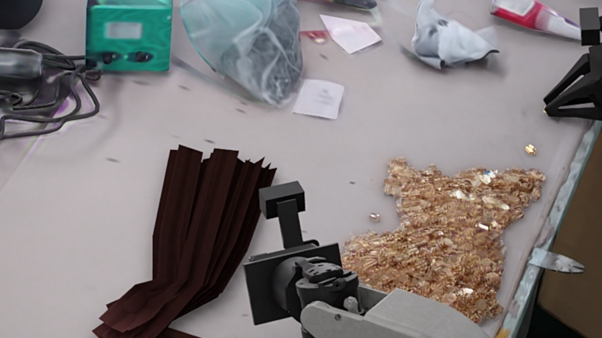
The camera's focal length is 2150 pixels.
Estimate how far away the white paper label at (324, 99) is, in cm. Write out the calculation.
True span ≈ 5.2 cm
Edge pixels: (299, 93), (340, 104)
Span in pixels = √((340 − 299)² + (104 − 93)²) = 42 px
Depth = focal length × true span ÷ span in pixels = 2150 × 5.2 ÷ 42 = 266.2 cm
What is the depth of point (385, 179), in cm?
250.2
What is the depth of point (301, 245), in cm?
223.1
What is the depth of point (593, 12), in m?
2.53
